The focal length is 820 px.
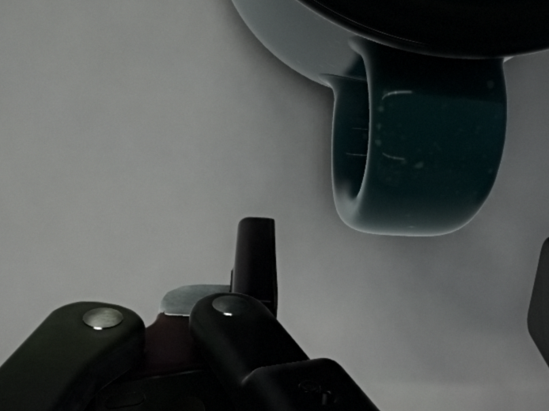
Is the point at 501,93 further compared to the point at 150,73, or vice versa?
the point at 150,73

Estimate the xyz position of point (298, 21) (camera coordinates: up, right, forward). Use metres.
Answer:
(0.037, 0.005, 0.166)

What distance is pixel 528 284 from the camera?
0.230m

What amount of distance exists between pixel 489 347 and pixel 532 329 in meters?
0.064

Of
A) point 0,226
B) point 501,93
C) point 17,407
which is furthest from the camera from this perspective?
point 0,226

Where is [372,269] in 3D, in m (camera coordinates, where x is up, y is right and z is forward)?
(-0.018, 0.027, 0.228)

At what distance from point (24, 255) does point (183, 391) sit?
123 mm

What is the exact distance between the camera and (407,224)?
16.4 centimetres

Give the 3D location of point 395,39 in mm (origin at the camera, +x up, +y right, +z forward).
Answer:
(28, 20, 136)

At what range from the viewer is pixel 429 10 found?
13.5 centimetres

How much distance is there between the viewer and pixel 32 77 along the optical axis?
0.738 feet

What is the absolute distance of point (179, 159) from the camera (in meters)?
0.226

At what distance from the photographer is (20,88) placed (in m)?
0.225

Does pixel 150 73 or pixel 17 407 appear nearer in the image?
pixel 17 407

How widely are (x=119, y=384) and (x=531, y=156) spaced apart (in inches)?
6.13

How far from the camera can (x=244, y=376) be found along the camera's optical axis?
103 mm

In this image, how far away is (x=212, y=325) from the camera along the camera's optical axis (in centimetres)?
11.5

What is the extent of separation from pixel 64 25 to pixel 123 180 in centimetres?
4.6

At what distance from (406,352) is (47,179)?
11.0 cm

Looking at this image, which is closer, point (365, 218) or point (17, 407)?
point (17, 407)

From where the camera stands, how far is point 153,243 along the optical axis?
226 millimetres

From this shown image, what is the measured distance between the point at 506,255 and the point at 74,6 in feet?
0.455

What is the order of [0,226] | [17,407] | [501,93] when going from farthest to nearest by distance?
[0,226] → [501,93] → [17,407]
